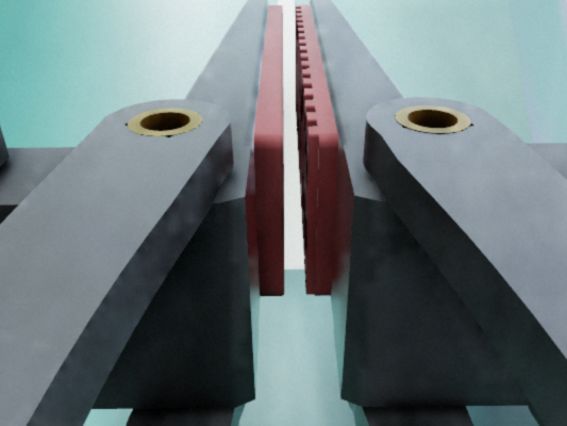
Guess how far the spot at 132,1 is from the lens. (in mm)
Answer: 183 mm.
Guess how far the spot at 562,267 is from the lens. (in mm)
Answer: 28 mm.
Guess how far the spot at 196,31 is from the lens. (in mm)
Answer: 175 mm.
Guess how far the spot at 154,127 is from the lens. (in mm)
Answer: 47 mm.
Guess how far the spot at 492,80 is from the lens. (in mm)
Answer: 162 mm.
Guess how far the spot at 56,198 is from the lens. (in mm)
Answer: 34 mm.
